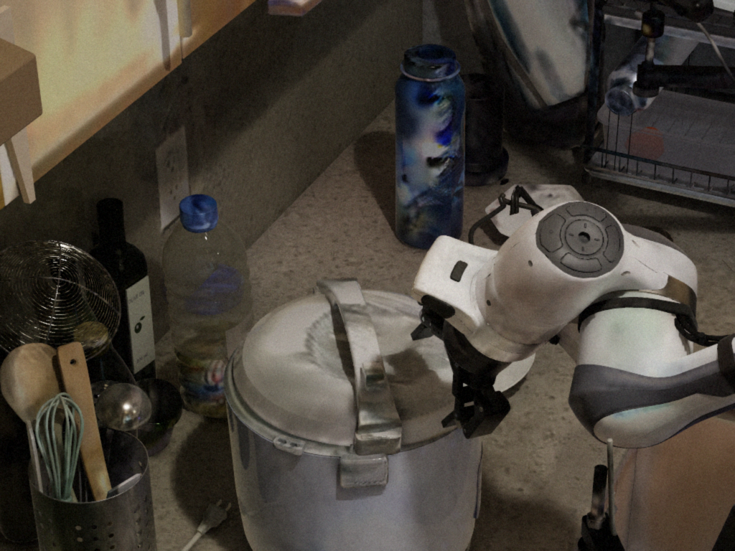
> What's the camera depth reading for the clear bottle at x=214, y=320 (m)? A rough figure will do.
2.0 m
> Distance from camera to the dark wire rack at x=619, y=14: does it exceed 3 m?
No
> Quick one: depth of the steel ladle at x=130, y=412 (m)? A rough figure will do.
1.8 m
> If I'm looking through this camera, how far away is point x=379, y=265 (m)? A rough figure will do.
2.4 m
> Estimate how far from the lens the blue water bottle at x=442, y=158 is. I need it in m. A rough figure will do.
2.3 m
